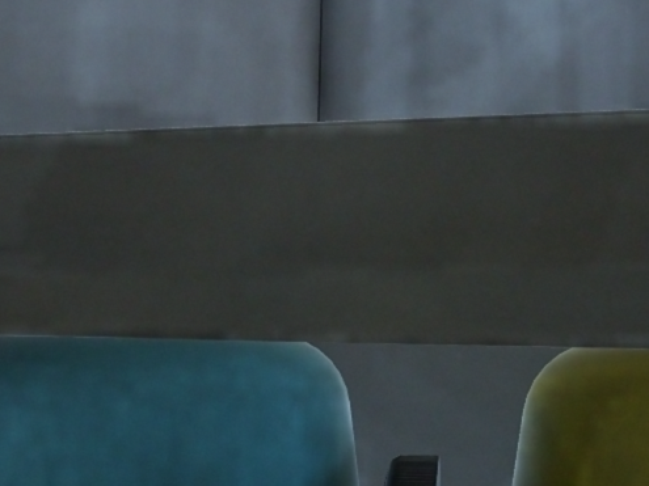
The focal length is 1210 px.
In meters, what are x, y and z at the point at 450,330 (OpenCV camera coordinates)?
(0.005, 0.003, 0.047)

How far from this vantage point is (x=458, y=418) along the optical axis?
1.054ft

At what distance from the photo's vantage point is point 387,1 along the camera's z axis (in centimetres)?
33.8

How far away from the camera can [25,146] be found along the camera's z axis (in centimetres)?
5.4

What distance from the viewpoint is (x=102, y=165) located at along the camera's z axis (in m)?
0.053

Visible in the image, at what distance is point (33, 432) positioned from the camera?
14.3 cm

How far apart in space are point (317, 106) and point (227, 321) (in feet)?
0.970

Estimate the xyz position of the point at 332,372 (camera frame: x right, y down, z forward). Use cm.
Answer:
(0.1, 1.8, 16.6)

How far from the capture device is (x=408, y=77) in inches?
13.15

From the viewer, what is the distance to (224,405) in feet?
0.482

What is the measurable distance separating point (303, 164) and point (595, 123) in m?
0.012

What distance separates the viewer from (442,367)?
0.324 m

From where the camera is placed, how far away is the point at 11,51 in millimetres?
211

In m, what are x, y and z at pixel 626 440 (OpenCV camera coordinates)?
(0.034, 0.022, 0.134)

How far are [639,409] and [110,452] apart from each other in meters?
0.061

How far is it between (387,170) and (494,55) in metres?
0.285
